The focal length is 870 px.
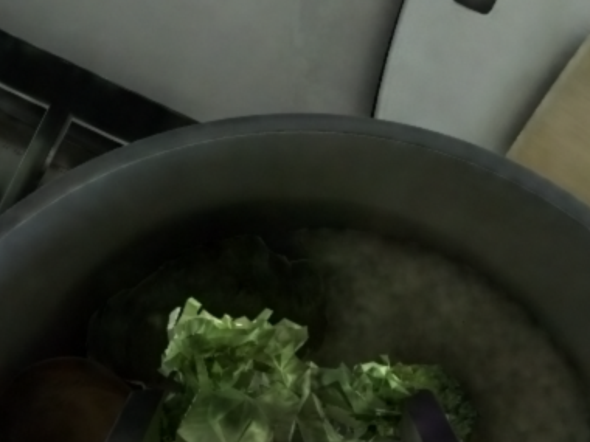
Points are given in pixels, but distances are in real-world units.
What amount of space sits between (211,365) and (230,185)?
0.271 feet

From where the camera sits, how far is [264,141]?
189 mm

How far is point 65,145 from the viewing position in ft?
1.114

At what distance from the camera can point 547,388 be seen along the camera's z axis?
0.259 m

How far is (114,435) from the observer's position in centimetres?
14.1

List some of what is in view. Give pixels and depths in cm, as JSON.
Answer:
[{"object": "green vegetable", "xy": [249, 368], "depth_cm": 16.7}]

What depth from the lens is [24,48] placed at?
0.986 ft

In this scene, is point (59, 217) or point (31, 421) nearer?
point (59, 217)

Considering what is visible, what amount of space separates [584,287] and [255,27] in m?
0.187

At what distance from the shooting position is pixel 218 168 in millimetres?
209

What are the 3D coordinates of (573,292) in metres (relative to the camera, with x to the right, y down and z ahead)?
(0.071, 0.018, 0.222)

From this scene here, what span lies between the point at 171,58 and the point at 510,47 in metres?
0.131

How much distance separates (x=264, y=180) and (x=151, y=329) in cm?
5.5

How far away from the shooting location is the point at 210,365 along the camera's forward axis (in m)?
0.158

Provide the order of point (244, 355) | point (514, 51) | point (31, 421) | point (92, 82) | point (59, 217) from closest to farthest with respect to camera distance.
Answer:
point (244, 355) < point (59, 217) < point (31, 421) < point (92, 82) < point (514, 51)

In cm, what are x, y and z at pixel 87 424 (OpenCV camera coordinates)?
(-5.7, 5.6, 23.5)

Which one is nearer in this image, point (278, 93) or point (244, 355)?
point (244, 355)

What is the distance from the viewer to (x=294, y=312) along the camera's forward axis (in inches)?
10.18
